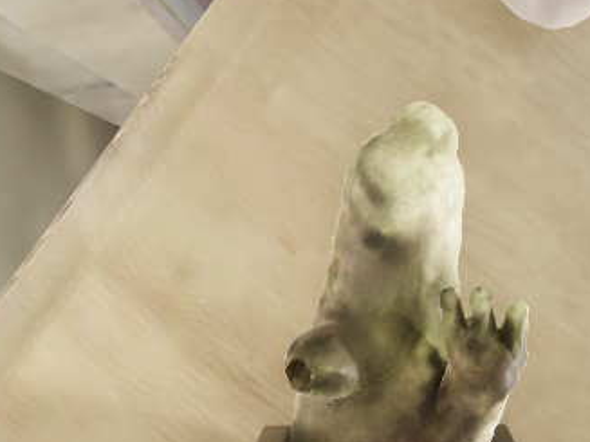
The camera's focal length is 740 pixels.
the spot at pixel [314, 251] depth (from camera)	0.225 m
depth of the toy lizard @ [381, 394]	0.140 m
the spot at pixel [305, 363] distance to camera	0.133 m
